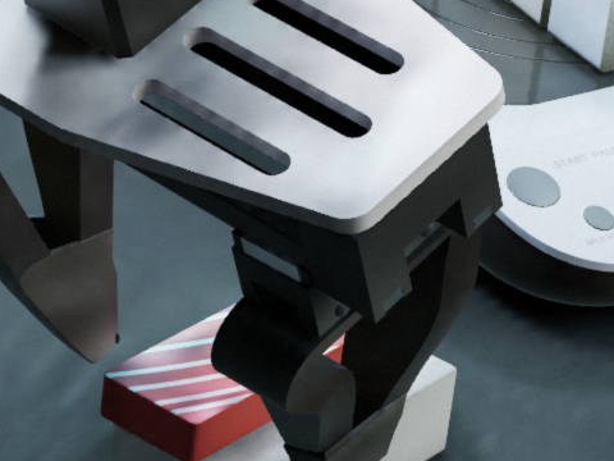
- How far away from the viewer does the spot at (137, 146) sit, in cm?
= 67
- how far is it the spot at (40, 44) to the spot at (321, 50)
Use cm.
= 5
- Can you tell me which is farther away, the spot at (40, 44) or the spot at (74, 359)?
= spot at (74, 359)
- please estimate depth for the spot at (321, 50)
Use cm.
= 68
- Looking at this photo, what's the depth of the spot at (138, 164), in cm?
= 67
